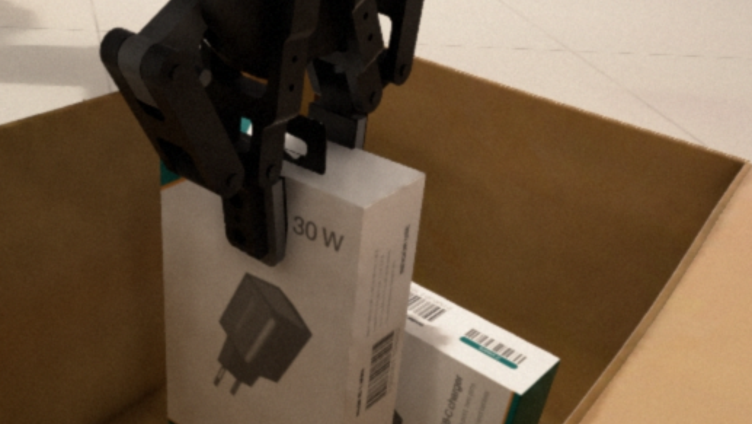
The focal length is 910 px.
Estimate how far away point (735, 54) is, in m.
1.262
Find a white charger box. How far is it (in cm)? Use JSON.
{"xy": [310, 348], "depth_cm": 33.8}
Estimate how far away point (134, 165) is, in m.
0.413
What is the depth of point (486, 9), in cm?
129.9
